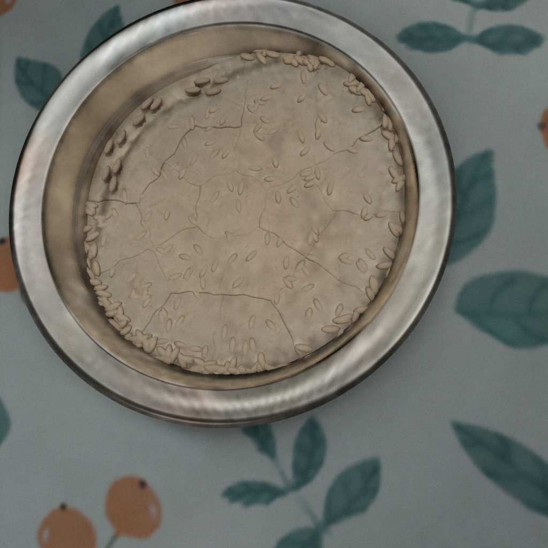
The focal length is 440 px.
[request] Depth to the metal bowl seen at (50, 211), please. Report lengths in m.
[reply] 0.14 metres
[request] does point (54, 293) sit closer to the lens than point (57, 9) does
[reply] Yes
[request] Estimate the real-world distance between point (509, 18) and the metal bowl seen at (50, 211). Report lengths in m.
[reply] 0.19 metres
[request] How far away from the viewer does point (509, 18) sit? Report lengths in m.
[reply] 0.17 metres
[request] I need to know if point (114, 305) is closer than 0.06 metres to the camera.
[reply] No
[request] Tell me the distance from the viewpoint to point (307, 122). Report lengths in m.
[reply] 0.14 metres
